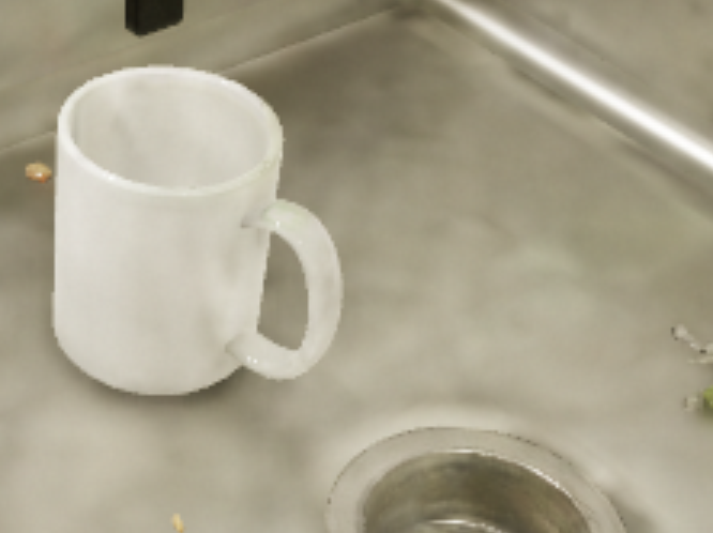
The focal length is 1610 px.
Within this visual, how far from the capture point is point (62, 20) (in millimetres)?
752

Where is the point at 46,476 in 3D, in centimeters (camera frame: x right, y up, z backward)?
(-11.5, -7.8, -58.6)

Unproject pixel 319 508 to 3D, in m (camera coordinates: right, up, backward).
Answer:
(-0.014, -0.090, -0.597)

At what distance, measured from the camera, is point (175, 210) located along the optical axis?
0.57 metres

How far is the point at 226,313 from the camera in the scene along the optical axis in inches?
24.06

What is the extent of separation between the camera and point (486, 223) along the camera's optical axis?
74.6cm

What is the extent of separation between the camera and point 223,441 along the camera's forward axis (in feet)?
2.02

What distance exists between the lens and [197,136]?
641 mm

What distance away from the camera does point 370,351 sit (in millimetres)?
668

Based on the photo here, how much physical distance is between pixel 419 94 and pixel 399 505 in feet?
0.86

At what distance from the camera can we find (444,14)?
888 millimetres

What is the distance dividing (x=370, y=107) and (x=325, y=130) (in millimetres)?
33
